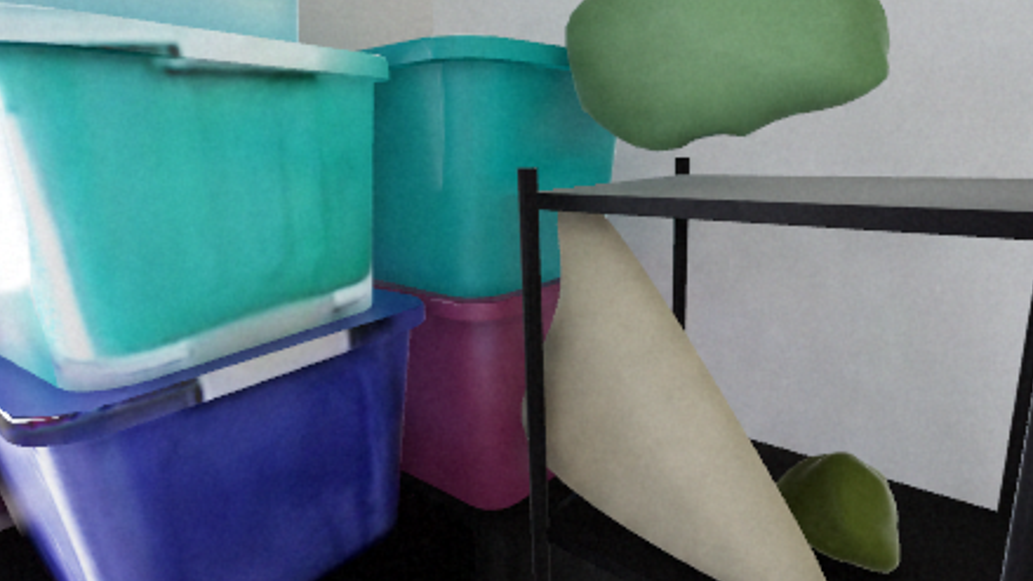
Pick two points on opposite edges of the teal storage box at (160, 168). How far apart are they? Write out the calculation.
Real size ≈ 28.1 cm
Edges: (145, 381), (171, 25)
Size in the image = √((171 - 145)² + (381 - 25)²) = 357 px
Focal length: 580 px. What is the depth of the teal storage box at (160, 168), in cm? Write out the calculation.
Distance = focal length · real size / size in the image = 580 · 28.1 / 357 = 45.7 cm
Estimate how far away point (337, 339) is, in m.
0.584
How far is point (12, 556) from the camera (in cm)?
73.2
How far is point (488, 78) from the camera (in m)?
0.612
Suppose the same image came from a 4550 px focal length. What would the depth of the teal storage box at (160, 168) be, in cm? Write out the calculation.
Distance = focal length · real size / size in the image = 4550 · 28.1 / 357 = 358.1 cm
